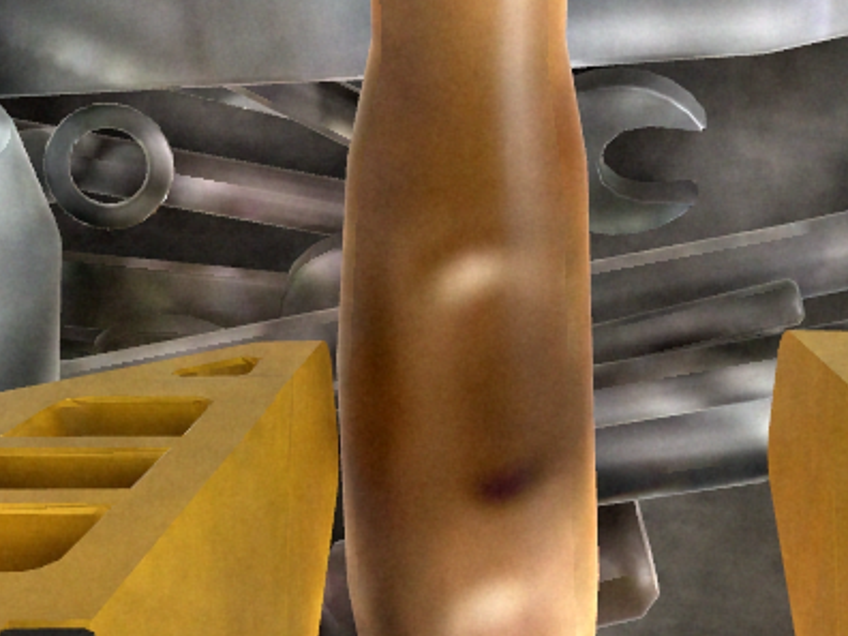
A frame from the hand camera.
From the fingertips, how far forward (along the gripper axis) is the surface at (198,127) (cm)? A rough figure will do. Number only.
5
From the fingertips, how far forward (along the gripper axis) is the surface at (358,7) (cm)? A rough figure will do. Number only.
3
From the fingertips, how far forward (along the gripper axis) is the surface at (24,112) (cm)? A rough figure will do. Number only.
5
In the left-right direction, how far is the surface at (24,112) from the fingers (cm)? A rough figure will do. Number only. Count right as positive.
-6
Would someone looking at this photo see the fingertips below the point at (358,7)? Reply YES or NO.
YES
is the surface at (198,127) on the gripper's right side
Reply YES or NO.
NO
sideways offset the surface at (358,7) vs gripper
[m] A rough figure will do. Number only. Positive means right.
-0.02
